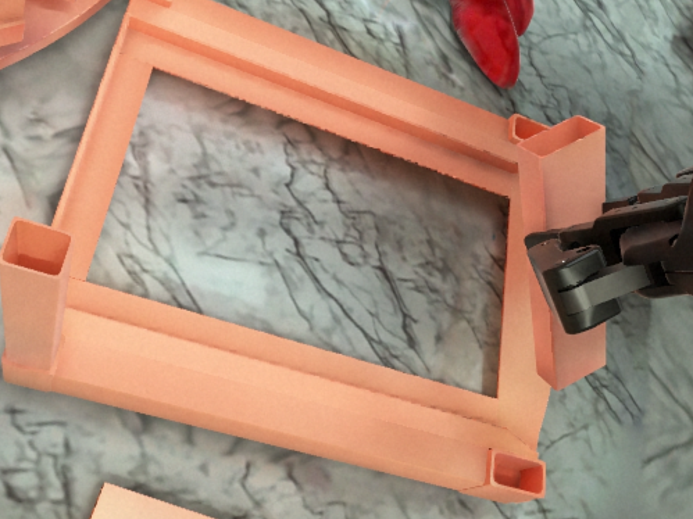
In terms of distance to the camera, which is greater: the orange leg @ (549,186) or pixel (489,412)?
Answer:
pixel (489,412)
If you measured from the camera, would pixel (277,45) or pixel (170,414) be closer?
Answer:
pixel (170,414)
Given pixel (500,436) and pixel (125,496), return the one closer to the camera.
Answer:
pixel (125,496)
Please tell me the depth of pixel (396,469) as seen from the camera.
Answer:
456 millimeters
